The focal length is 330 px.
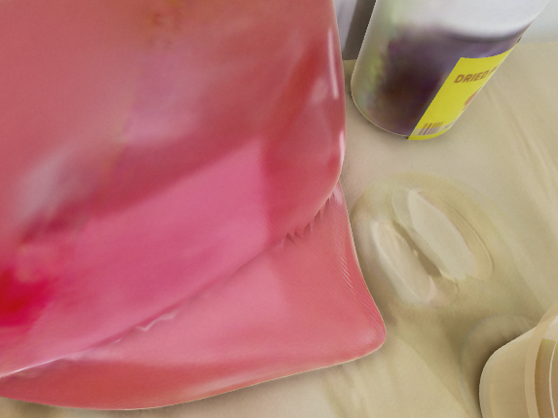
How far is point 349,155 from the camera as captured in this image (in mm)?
188

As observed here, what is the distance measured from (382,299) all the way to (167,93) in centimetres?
12.3

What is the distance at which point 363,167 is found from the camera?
0.18m

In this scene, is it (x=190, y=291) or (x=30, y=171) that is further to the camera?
(x=190, y=291)

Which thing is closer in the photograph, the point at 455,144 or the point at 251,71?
the point at 251,71

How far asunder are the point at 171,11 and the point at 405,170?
0.14m

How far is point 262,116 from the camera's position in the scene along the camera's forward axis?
111 millimetres

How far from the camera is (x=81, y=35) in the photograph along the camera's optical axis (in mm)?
85

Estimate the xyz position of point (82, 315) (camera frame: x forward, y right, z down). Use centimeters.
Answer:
(10.6, -6.2, 3.4)

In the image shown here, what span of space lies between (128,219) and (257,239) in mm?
52

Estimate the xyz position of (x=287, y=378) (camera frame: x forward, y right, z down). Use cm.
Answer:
(13.6, 0.4, 7.0)

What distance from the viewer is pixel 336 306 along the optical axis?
13.9cm

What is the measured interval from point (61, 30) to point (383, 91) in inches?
5.63

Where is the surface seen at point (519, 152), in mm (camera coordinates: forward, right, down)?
(196, 141, -33)

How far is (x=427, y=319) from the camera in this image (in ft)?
0.49

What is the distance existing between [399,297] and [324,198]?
5.8 centimetres

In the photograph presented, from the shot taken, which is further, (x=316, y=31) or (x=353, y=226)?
(x=353, y=226)

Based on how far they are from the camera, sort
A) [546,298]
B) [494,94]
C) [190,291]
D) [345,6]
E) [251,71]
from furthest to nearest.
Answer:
[494,94] → [345,6] → [546,298] → [190,291] → [251,71]

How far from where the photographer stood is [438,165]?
7.41 inches

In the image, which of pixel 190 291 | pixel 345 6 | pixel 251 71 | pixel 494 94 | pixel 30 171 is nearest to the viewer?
pixel 30 171

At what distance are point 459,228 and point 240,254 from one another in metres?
0.11

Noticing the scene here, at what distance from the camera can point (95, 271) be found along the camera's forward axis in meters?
0.10

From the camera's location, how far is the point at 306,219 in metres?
0.15
